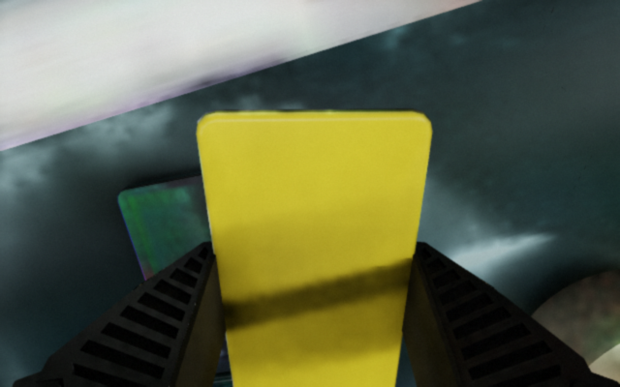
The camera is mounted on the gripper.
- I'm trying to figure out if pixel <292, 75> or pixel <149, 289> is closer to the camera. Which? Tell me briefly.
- The nearer one is pixel <149, 289>.
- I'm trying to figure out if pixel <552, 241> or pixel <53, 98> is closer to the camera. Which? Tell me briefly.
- The nearer one is pixel <53, 98>.
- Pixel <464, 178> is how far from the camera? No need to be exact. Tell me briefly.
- Roughly 18 cm.
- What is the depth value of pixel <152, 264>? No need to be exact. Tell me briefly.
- The camera is 18 cm from pixel <152, 264>.
